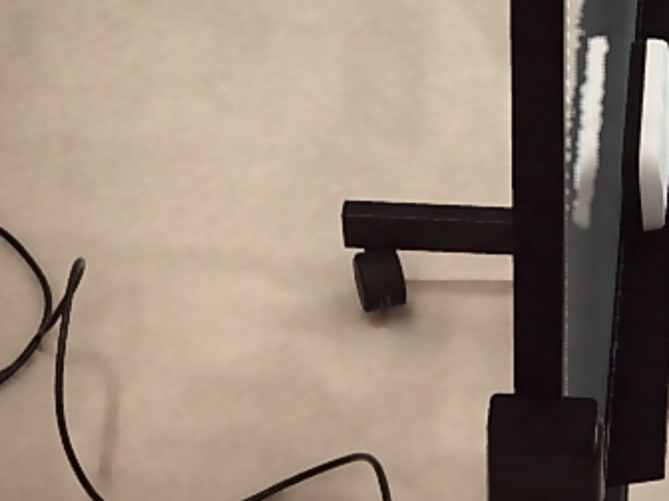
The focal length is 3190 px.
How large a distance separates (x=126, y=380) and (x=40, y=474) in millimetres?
127

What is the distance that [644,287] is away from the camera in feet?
6.360

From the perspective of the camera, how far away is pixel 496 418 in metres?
1.210

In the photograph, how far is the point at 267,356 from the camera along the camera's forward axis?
2849 mm

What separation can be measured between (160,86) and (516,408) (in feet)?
6.358

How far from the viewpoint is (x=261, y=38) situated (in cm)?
316.5

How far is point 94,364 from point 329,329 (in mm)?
212

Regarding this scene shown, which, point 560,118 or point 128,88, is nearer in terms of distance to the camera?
point 560,118

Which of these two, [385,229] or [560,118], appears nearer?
[560,118]

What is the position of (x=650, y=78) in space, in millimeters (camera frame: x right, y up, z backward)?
(197, 107, -1984)

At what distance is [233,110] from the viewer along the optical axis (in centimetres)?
309.1

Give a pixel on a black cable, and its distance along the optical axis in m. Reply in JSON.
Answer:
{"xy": [80, 261], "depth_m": 2.711}

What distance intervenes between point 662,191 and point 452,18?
124.7 cm

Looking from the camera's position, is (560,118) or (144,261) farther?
(144,261)

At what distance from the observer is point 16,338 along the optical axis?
288.7 cm

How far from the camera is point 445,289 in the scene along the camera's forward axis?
113.97 inches

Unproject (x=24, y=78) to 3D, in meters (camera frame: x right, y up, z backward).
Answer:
(-0.304, 0.169, -3.146)

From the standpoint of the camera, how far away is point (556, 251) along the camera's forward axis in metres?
1.162
